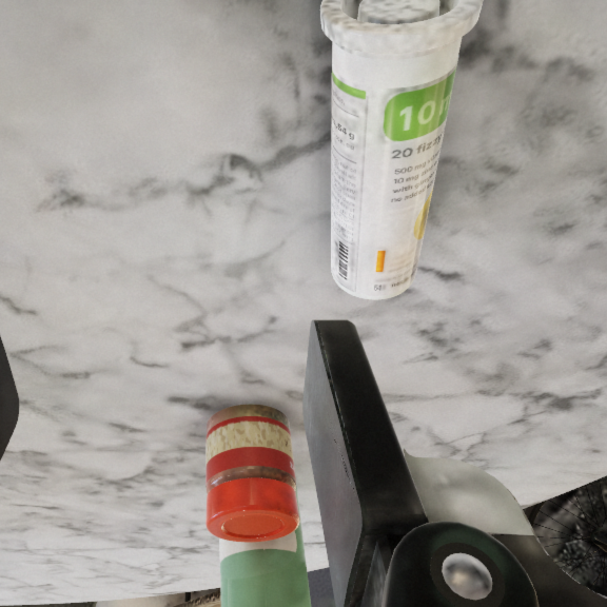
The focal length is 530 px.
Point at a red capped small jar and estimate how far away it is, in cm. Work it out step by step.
Location: (265, 446)
Edge pixels: (205, 449), (291, 446)
Size in the image = √((291 - 205)² + (449 - 446)²) = 86 px
Actual size ≈ 4.3 cm
Depth = focal length · actual size / size in the image = 530 · 4.3 / 86 = 26.5 cm
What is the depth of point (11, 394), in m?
0.09
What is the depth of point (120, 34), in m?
0.14
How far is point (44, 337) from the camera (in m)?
0.23
